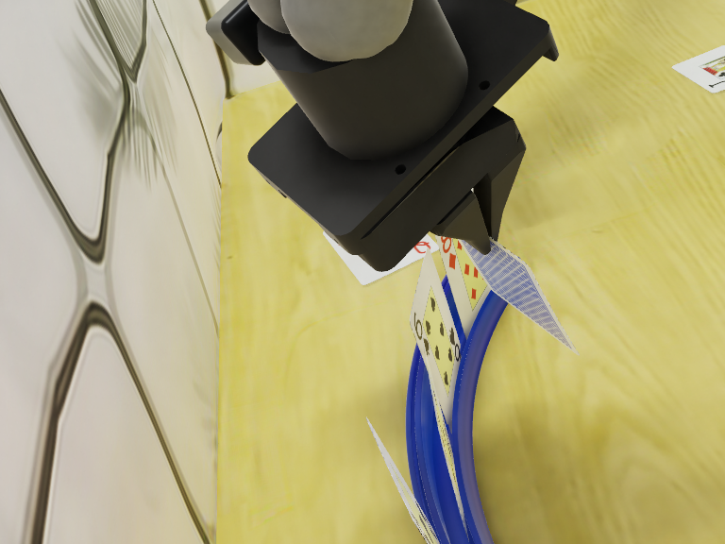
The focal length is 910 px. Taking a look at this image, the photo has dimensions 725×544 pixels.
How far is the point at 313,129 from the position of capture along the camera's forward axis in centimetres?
32.9

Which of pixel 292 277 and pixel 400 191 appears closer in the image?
pixel 400 191

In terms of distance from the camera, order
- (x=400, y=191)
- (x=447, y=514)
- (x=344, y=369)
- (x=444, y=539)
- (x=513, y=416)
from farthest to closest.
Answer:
(x=344, y=369)
(x=513, y=416)
(x=447, y=514)
(x=444, y=539)
(x=400, y=191)

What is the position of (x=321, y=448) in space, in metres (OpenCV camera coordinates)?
(-0.024, 0.104, 0.537)

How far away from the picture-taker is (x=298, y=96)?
0.291 metres

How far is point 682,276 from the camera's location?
0.565m

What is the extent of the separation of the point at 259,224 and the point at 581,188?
262mm

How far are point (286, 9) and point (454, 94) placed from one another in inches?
2.58

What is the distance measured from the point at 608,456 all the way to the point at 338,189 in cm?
24.8

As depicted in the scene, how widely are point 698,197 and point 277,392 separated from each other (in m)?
0.312

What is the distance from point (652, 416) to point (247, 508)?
9.01 inches

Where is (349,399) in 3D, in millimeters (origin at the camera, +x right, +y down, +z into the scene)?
(-8, 79, 562)

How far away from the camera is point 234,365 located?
62.1cm

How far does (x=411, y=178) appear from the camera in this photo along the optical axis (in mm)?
300

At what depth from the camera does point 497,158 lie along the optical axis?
1.051 feet

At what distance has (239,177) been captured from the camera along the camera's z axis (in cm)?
83.0

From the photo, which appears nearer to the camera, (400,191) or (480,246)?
(400,191)

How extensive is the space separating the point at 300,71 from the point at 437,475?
27.1 centimetres

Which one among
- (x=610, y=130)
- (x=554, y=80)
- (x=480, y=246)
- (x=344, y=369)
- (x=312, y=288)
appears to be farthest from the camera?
(x=554, y=80)

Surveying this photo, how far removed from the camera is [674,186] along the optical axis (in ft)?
2.090

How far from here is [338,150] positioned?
0.316m

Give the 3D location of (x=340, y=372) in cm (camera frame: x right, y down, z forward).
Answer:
(-1.4, 6.4, 58.4)

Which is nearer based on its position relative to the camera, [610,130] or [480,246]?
[480,246]
